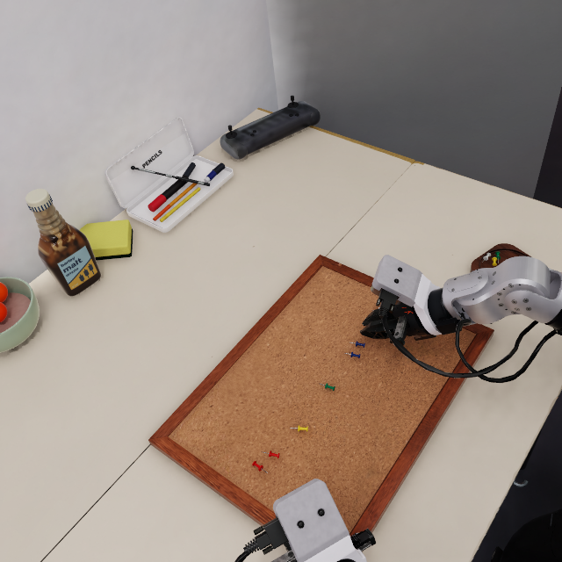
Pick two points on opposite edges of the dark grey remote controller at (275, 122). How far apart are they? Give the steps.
Actual size ~ 21.3 cm
Endpoints: (222, 147), (311, 106)
Apparent size = sqrt((311 - 222)**2 + (147 - 106)**2) = 98 px
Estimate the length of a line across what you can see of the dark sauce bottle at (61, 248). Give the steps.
Actual size ~ 7.7 cm
Endpoints: (42, 261), (84, 233)
Apparent size = sqrt((84 - 42)**2 + (261 - 233)**2) = 50 px
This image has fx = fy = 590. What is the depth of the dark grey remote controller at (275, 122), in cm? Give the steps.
Distance from the camera = focal length * actual size / apparent size = 590 * 21.3 / 98 = 128.2 cm
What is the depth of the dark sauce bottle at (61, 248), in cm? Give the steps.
Distance from the camera = focal length * actual size / apparent size = 590 * 7.7 / 50 = 90.9 cm
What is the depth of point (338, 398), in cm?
78.5
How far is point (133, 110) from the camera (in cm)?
105.1
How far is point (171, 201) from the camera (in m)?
1.115
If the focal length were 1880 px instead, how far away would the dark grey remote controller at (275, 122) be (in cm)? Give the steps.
Distance from the camera = focal length * actual size / apparent size = 1880 * 21.3 / 98 = 408.6 cm
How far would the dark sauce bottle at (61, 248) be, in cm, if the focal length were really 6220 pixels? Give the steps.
Distance from the camera = focal length * actual size / apparent size = 6220 * 7.7 / 50 = 957.9 cm
